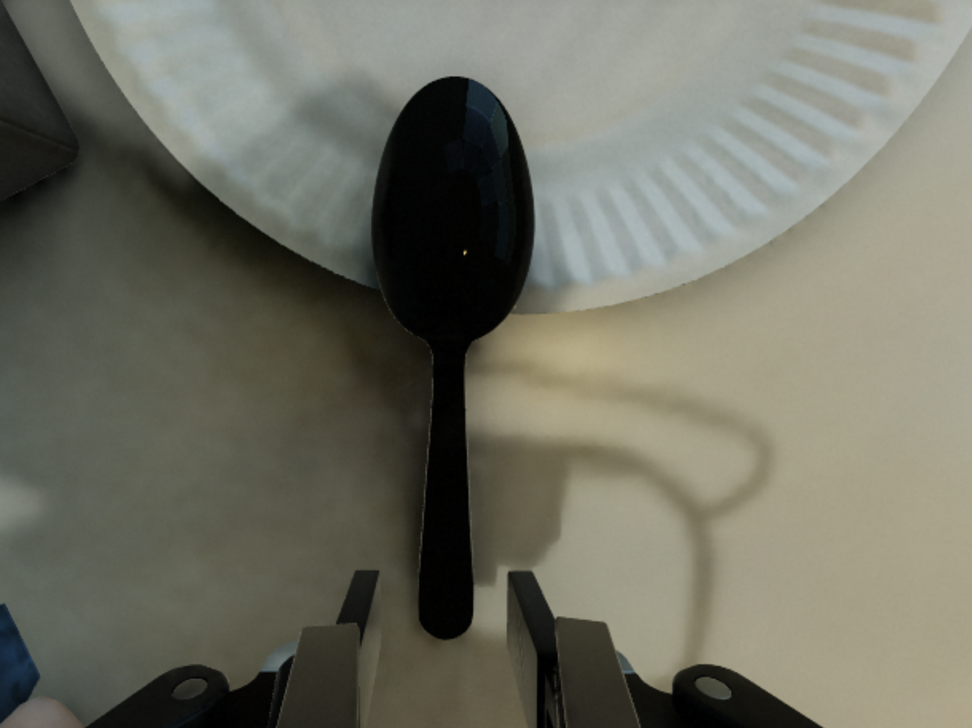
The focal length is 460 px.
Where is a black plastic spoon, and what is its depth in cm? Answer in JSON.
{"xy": [472, 183], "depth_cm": 9.7}
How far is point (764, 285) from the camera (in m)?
0.134
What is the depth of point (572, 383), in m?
0.139
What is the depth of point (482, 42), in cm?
12.2
